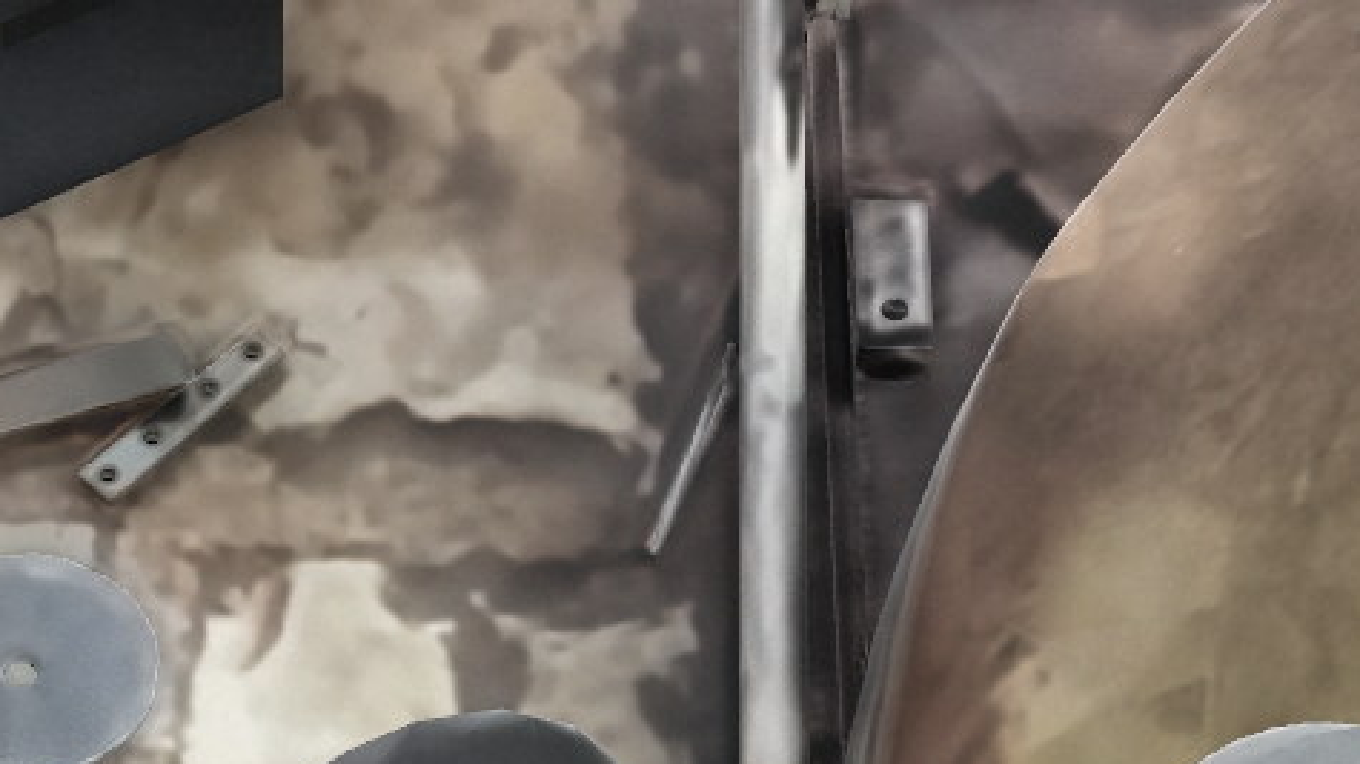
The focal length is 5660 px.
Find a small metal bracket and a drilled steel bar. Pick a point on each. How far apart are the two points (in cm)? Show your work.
Small metal bracket: at (897, 276), depth ≈ 223.5 cm
Drilled steel bar: at (196, 410), depth ≈ 220.7 cm
Offset in the image plane ≈ 28.1 cm
Depth offset = 223.5 − 220.7 = 2.8 cm
Distance = √(offset in the image plane² + depth offset²) = √(28.1² + 2.8²) = 28.2 cm
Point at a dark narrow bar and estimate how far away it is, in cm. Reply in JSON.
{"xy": [848, 530], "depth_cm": 217.8}
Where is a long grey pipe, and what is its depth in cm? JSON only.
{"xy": [774, 424], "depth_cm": 218.8}
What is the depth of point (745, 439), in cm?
219.2
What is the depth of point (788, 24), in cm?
229.8
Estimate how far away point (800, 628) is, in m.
2.142
